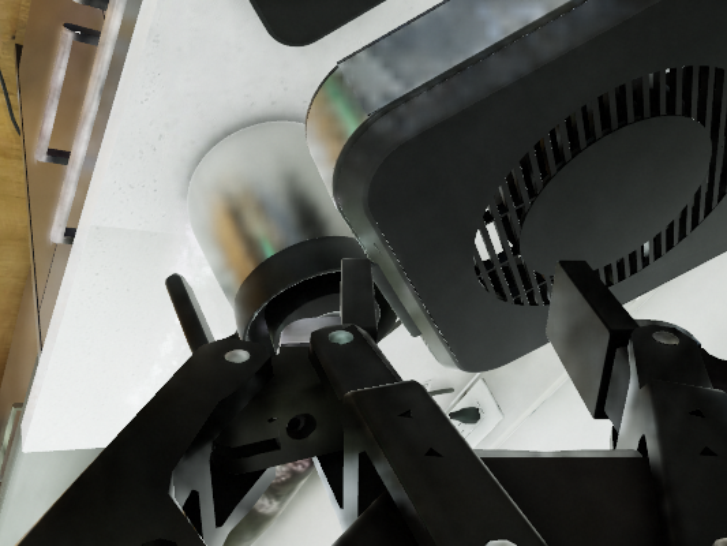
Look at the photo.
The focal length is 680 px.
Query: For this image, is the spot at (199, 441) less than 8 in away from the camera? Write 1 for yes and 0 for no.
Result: 1
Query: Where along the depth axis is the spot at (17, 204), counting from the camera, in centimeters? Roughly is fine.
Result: 164 cm
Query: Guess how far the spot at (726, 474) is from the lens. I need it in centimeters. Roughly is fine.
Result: 9 cm
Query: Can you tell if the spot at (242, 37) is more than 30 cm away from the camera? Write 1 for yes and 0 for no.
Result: 1
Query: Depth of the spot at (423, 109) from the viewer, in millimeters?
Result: 193 mm
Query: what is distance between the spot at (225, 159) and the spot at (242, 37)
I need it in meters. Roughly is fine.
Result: 0.10 m
